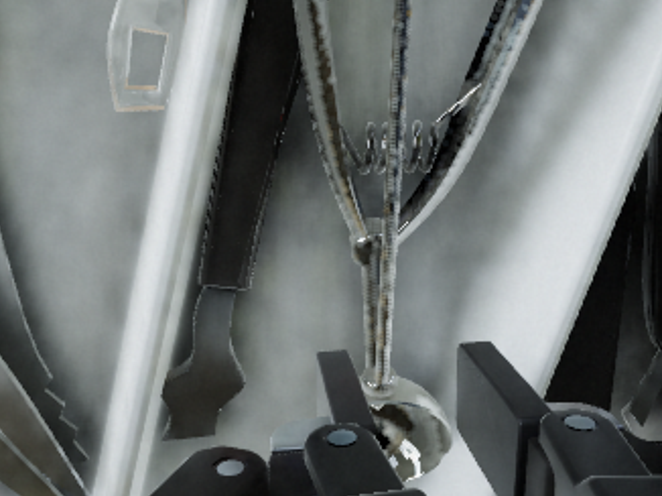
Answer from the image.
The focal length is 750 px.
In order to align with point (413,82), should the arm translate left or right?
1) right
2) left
1
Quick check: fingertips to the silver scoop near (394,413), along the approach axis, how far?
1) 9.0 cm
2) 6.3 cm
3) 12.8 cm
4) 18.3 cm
2
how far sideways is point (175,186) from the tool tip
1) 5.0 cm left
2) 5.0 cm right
1
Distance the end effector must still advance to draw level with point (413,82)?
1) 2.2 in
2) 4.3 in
1
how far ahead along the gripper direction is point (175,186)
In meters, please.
0.013 m
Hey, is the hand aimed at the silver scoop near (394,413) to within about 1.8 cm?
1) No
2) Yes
1
